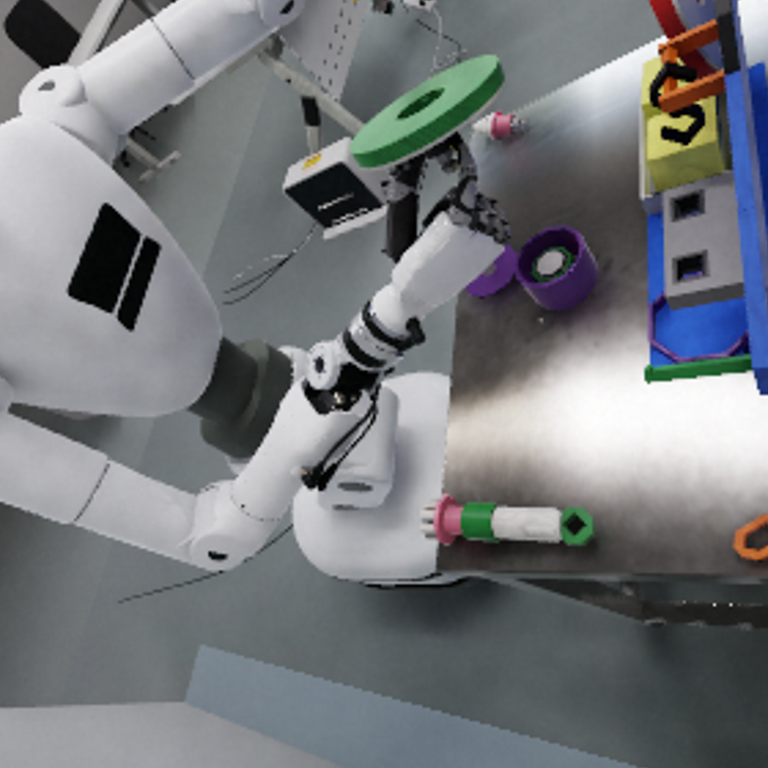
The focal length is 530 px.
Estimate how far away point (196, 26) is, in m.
0.654
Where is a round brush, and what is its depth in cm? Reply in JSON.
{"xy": [434, 511], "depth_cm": 49.3}
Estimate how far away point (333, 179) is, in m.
2.029
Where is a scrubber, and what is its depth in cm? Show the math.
Location: (489, 525)
Endpoints: (461, 521), (594, 526)
Span in the image = √((594 - 461)² + (526 - 521)²) = 133 px
True span ≈ 11.5 cm
Depth = focal length · true span / span in the image = 530 · 11.5 / 133 = 45.8 cm
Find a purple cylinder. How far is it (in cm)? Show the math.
Location: (582, 281)
Endpoints: (538, 233), (573, 303)
Span in the image = √((573 - 538)² + (303 - 233)²) = 78 px
True span ≈ 8.3 cm
Depth = focal length · true span / span in the image = 530 · 8.3 / 78 = 56.4 cm
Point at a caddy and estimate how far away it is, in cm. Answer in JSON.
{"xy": [711, 234], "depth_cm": 35.7}
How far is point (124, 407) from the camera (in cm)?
68.4
